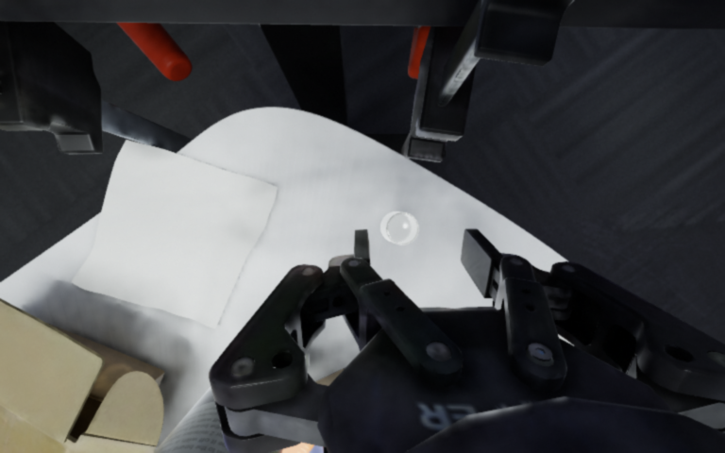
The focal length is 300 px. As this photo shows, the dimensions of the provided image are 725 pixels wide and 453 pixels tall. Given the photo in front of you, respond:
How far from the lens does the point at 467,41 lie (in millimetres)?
97

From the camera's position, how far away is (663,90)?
957 mm

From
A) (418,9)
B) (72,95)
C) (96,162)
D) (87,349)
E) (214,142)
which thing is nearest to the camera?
(418,9)

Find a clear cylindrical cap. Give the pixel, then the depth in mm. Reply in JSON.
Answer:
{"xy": [400, 234], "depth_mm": 196}

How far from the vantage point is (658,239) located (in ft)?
3.186

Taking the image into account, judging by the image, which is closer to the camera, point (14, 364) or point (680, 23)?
point (680, 23)

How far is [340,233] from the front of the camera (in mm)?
230

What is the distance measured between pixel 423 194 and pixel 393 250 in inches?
1.94

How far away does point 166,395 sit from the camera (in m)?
0.231

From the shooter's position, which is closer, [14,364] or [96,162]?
[14,364]

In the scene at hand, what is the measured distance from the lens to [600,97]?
0.954 m

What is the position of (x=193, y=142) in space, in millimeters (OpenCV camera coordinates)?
(-128, -64, 226)

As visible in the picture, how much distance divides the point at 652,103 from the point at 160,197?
1.366 m

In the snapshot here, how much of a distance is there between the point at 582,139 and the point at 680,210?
40.1cm

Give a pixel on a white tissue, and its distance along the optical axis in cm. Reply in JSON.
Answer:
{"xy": [164, 226], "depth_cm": 22.5}

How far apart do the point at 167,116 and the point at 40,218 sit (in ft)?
1.679

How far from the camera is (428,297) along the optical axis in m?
0.233

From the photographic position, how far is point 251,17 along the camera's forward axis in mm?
103

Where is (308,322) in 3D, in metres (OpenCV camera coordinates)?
(-0.022, 0.039, 0.120)
